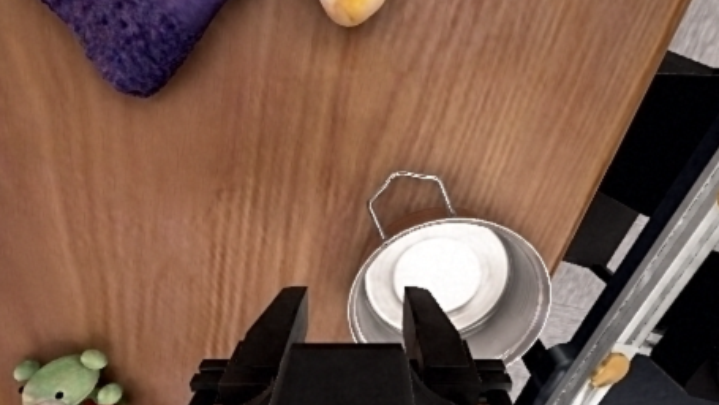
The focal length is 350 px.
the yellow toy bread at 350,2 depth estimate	13 centimeters
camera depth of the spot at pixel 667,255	23 centimeters
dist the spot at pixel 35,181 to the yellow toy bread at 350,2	18 centimeters
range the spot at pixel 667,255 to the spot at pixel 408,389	26 centimeters
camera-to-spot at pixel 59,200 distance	19 centimeters
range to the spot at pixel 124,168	18 centimeters
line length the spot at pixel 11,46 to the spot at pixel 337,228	17 centimeters
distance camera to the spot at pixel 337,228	19 centimeters
